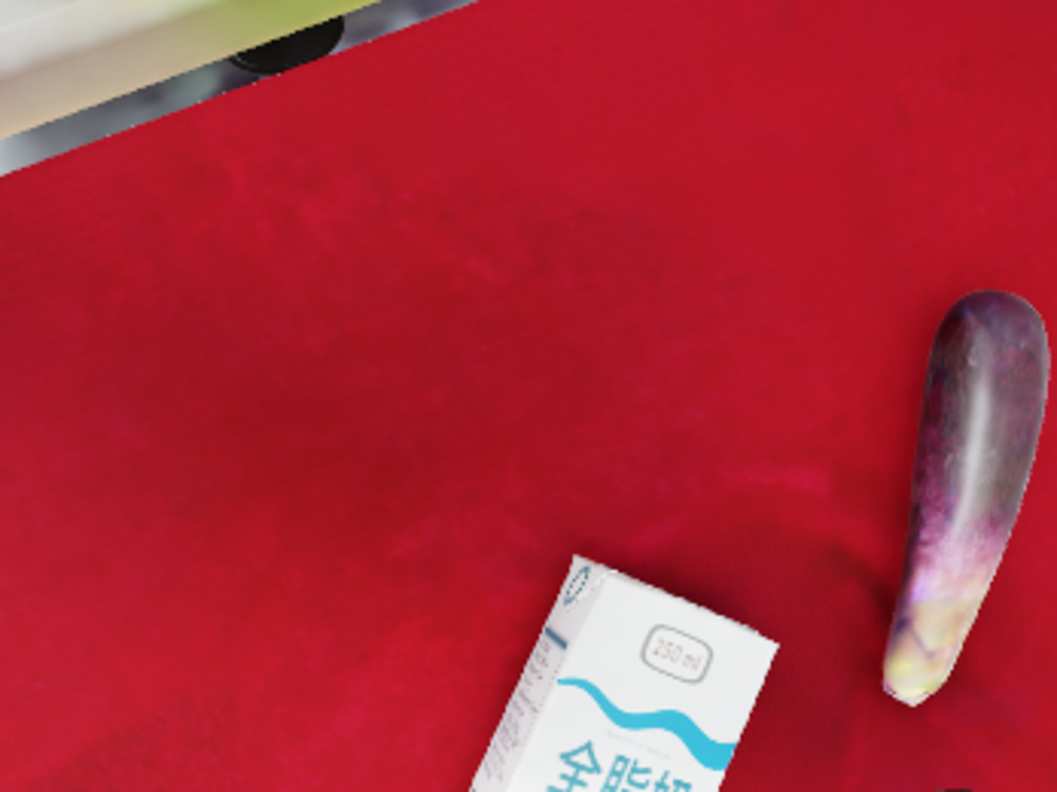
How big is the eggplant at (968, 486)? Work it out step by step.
Actual size ≈ 14.8 cm
Edge pixels: (935, 688), (1002, 290)
Size in the image = √((1002 − 935)² + (688 − 290)²) = 404 px
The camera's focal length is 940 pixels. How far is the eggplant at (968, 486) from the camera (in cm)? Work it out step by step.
Depth = focal length × actual size ÷ size in the image = 940 × 14.8 ÷ 404 = 34.4 cm
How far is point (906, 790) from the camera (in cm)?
37.6
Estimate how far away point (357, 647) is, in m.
0.304
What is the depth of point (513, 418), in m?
0.319
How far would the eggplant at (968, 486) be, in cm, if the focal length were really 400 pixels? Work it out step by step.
Depth = focal length × actual size ÷ size in the image = 400 × 14.8 ÷ 404 = 14.7 cm
